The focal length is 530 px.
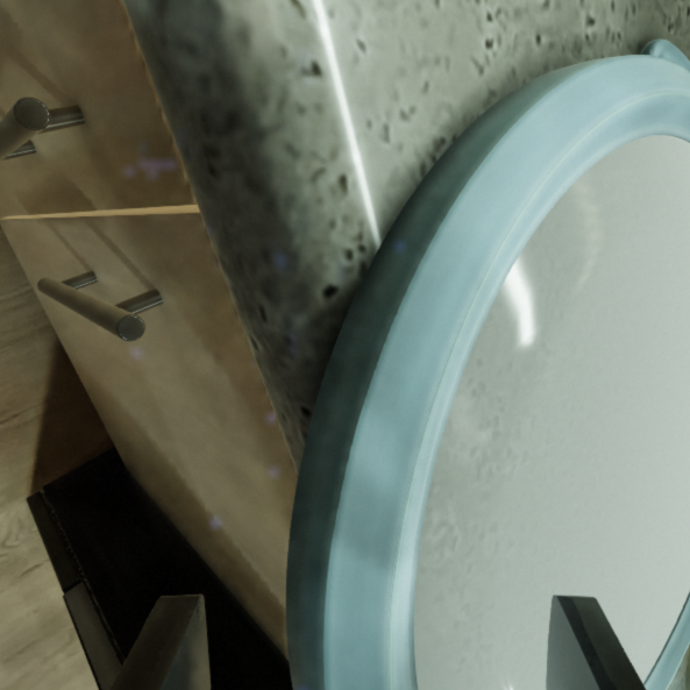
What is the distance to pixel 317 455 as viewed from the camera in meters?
0.09

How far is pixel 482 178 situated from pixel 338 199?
2.6 cm

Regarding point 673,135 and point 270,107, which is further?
point 673,135

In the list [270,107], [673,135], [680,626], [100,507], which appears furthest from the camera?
[100,507]

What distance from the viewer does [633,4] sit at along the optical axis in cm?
13.4

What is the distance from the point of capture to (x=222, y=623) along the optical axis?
54.0cm

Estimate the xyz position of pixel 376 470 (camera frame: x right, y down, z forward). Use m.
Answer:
(0.005, 0.020, 0.086)

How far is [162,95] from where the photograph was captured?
3.64 inches

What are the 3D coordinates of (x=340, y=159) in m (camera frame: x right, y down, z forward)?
(-0.001, -0.031, 0.088)

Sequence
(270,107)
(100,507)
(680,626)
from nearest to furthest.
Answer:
(270,107) → (680,626) → (100,507)

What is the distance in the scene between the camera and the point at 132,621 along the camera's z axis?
0.57m

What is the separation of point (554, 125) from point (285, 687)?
0.50 metres

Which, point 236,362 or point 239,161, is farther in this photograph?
point 236,362

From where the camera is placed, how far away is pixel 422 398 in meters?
0.09

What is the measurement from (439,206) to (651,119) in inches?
2.68

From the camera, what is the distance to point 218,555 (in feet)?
1.72

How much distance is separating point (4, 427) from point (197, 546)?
16.83 inches

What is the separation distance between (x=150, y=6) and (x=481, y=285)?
0.223 feet

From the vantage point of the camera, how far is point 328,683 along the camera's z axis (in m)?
0.09

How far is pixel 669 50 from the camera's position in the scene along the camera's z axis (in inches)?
5.56

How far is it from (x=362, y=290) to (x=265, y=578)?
1.168 ft

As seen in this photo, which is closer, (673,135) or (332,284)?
(332,284)

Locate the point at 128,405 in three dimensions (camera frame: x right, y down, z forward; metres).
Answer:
(-0.212, 0.059, 0.538)
